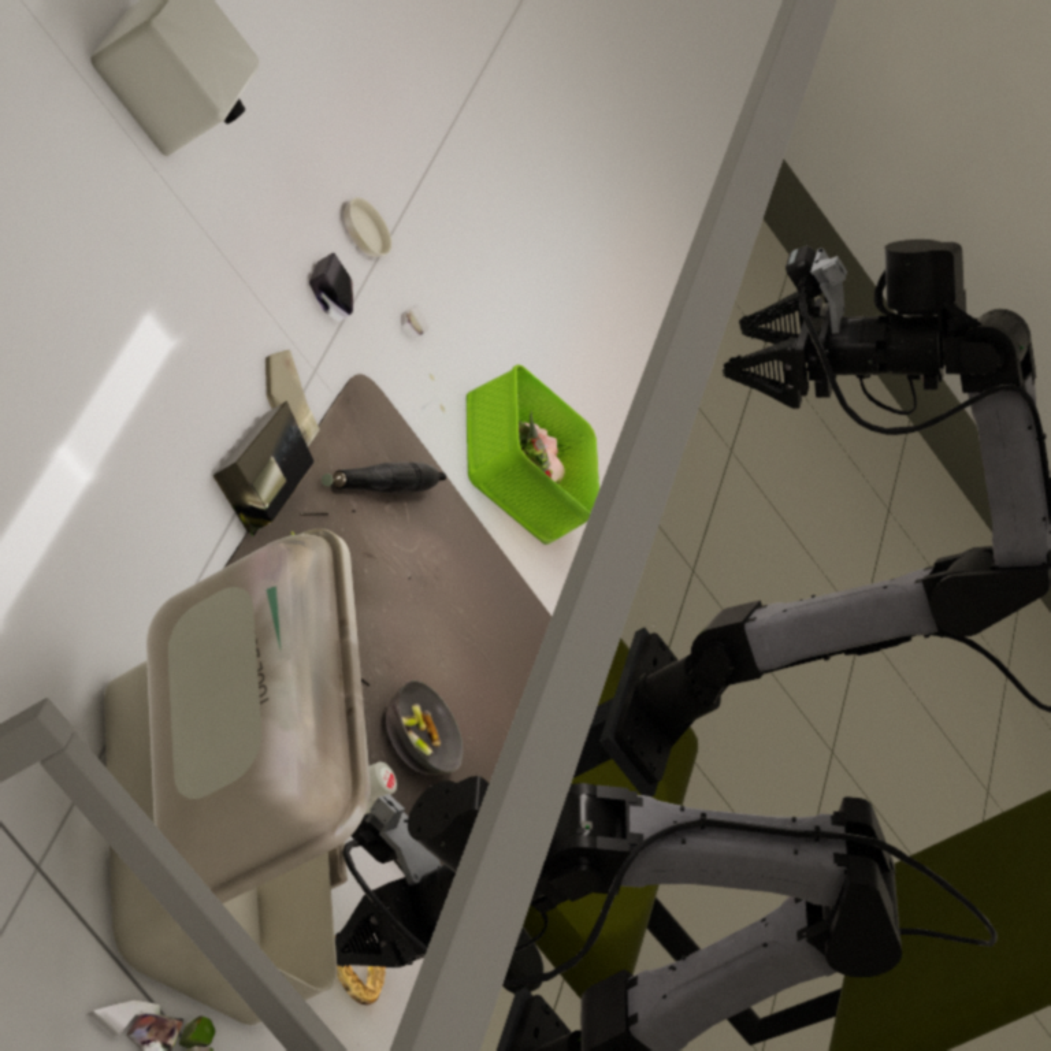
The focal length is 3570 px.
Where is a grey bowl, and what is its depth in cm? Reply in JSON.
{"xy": [426, 765], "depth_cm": 324.1}
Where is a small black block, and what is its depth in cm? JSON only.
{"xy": [326, 281], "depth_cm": 351.6}
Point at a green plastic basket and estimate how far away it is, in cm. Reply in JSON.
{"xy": [576, 493], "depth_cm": 370.6}
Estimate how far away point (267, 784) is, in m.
2.661
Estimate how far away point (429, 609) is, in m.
3.421
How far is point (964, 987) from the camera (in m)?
4.031
